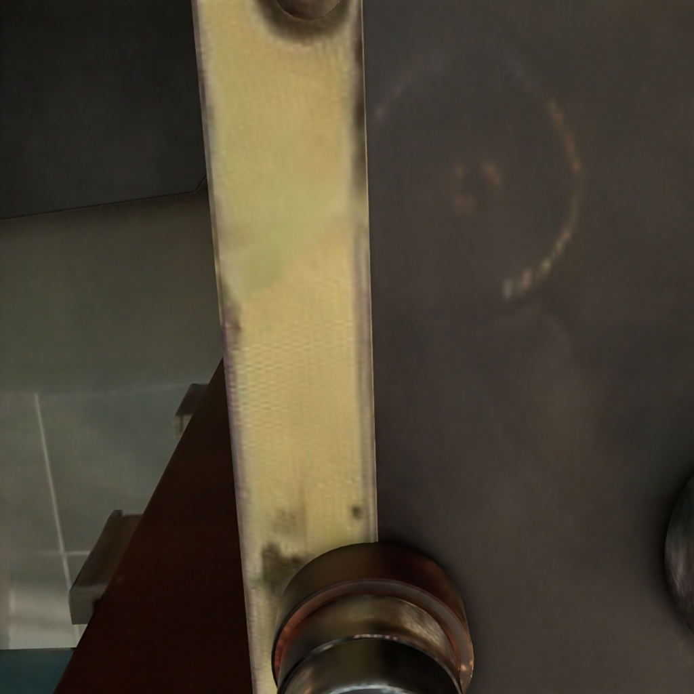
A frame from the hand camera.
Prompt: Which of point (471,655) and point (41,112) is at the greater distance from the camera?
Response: Point (41,112)

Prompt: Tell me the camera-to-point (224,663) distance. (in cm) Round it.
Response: 41 centimeters

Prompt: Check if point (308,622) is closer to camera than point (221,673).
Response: Yep

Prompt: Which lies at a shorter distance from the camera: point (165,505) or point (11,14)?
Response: Point (165,505)

